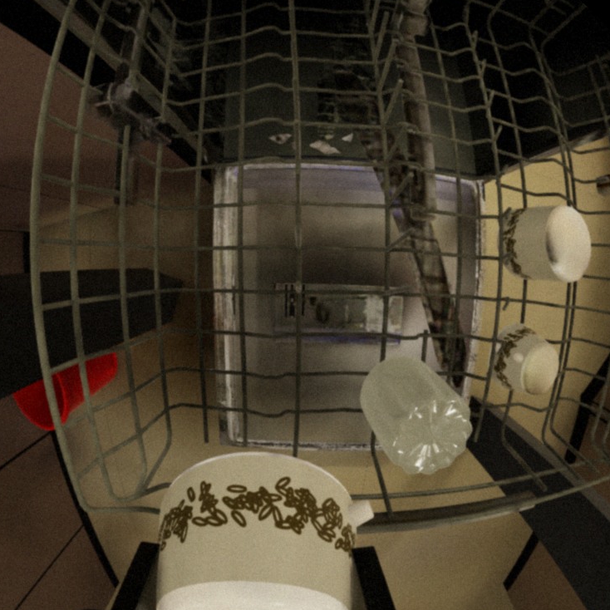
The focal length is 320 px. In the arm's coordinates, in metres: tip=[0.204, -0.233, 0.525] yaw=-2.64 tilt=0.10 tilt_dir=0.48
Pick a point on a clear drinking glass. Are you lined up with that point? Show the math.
Clear drinking glass: pixel (401, 392)
Where the gripper would land: (294, 317)
Gap right in the picture ≈ 0.081 m
Gap up in the picture ≈ 0.007 m (measured parallel to the ground, though from here the point appears below the landing spot)
Picture right, in the arm's axes = (cos(yaw), sin(yaw)) = (cos(-2.64), sin(-2.64)) = (-0.877, -0.481)
Picture up, in the arm's axes = (-sin(yaw), cos(yaw)) = (0.481, -0.877)
Move = gap right × picture right + gap up × picture up = 0.081 × (-0.877, -0.481) + 0.007 × (0.481, -0.877) = (-0.068, -0.045) m
Goal = tip + move = (0.204, -0.233) + (-0.068, -0.045) = (0.136, -0.278) m
Distance to move = √((-0.068)² + (-0.045)²) = 0.082 m
Lined up (within 0.02 m)? 0.082 ≥ 0.02, so no
